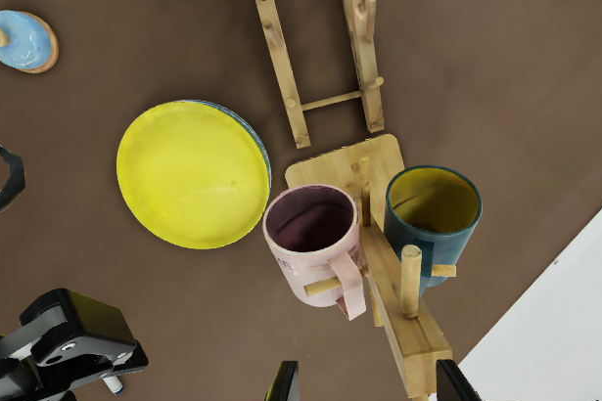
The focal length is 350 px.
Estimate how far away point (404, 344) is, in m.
0.181
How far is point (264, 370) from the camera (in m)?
0.559
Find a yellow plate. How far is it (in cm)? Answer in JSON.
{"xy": [181, 149], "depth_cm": 43.5}
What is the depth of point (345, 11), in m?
0.425
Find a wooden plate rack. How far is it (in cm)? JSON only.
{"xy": [366, 69], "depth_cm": 41.4}
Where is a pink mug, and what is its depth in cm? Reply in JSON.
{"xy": [323, 212], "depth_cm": 35.6}
